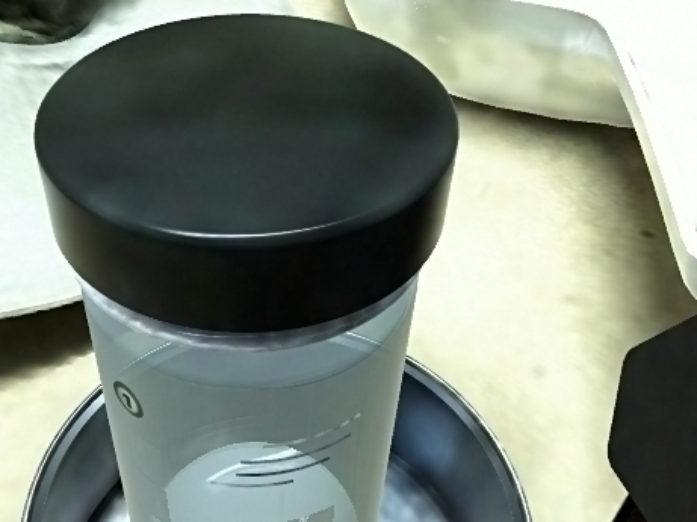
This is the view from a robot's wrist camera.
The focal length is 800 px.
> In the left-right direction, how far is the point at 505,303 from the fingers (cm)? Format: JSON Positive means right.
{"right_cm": 7.3}
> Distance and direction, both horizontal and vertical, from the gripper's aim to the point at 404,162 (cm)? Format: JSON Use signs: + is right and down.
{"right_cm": 2.0, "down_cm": -1.7}
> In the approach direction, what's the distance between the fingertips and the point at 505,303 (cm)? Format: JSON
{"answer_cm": 13.7}
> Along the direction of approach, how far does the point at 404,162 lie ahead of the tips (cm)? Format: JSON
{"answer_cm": 1.9}
